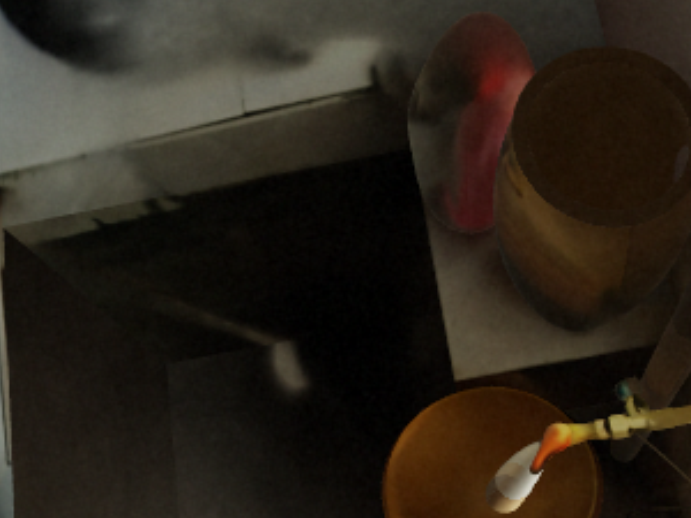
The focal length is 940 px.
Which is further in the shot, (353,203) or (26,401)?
(353,203)

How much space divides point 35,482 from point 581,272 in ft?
2.947

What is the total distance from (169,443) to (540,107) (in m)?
1.279

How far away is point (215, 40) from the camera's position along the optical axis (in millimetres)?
1632

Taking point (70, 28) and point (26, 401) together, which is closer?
point (26, 401)

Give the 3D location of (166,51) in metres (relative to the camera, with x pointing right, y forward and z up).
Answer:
(-0.295, 1.639, 0.341)

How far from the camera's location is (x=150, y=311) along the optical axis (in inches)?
76.39

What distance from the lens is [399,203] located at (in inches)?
65.10

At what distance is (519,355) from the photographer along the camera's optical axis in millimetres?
1330

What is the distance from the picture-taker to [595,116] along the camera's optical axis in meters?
1.253

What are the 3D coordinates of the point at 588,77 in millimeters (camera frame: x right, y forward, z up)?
(298, 1161, 221)

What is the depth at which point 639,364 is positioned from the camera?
4.551 feet

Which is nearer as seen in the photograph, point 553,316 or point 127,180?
point 553,316

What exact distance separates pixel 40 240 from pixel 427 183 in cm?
66.5

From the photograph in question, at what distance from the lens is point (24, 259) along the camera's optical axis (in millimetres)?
1606

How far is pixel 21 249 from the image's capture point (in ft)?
5.267

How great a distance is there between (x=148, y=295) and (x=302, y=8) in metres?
0.629

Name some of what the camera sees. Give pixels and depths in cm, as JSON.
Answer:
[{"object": "yellowish rod", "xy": [650, 420], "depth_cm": 102.3}, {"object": "brown vat", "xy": [602, 166], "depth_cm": 133.3}]
